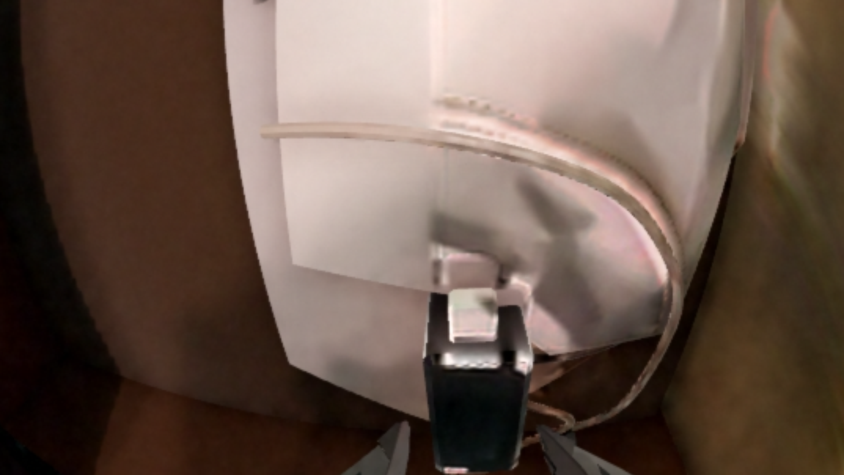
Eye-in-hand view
The spot at pixel x=374, y=219 is the target. How far do I shift sideways and vertically to align?
27mm to the left, 65mm up
The spot at pixel x=73, y=62: left or right of the hand?
left
How far across, left or right, is the spot at pixel x=737, y=252 from the jaws?
93mm to the right
How far is it, along the gripper's heading, from the fingertips to the spot at pixel x=73, y=62?
~28mm
